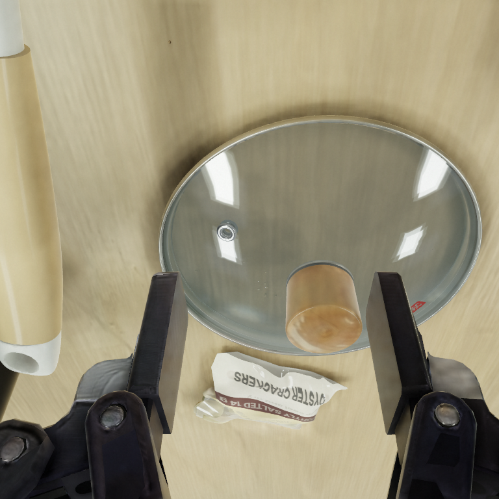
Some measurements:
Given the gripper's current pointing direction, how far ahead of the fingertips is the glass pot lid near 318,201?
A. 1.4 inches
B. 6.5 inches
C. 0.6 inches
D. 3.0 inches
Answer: D. 3.0 inches
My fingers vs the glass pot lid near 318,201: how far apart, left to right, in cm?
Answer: 2.0 centimeters right
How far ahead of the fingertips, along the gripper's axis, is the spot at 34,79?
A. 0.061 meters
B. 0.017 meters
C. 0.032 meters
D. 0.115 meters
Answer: C. 0.032 meters
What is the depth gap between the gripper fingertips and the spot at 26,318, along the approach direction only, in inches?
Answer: 0.4 inches
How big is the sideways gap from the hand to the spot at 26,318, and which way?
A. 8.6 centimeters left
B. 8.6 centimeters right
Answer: A. 8.6 centimeters left
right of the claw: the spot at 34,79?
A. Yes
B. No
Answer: B. No
